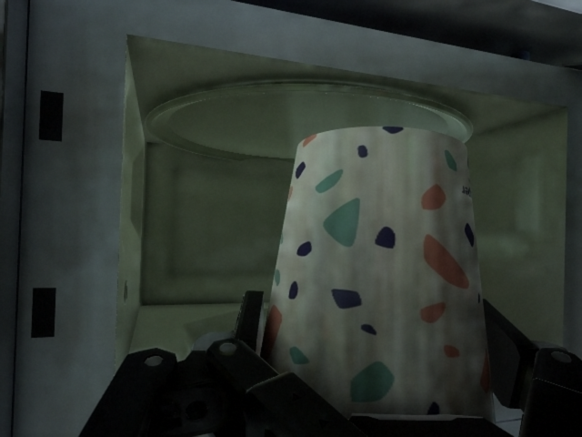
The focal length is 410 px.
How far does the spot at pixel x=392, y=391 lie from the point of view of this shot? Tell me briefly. Maybe 10.6 cm.
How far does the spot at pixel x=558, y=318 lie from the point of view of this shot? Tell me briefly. Maybe 30.6 cm.
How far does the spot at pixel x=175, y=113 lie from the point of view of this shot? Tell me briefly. Maybe 33.8 cm.
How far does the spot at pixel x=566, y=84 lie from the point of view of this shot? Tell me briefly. Maybe 30.5 cm.
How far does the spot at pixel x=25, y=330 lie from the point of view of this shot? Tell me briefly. Maybe 19.7 cm.
